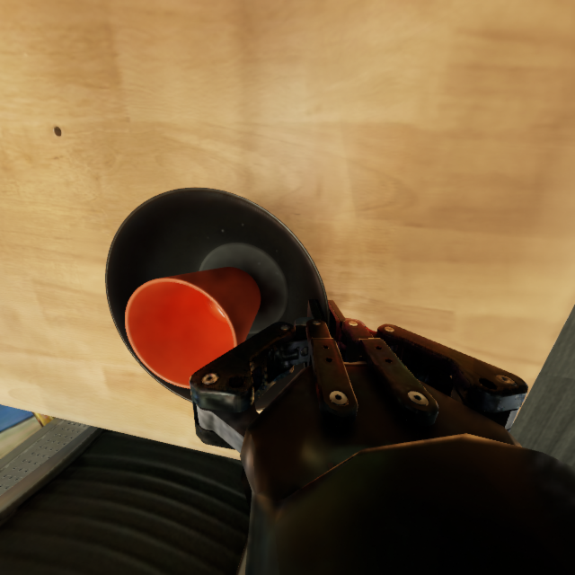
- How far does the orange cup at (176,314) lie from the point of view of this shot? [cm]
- It's 18.2 centimeters away.
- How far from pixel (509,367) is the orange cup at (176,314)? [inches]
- That's roughly 13.1 inches.
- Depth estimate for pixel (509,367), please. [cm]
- Close to 23.2 centimeters.
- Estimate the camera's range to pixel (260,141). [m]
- It's 0.205 meters away.
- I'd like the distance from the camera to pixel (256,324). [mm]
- Maybe 224 millimeters.
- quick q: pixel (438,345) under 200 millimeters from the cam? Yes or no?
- Yes.
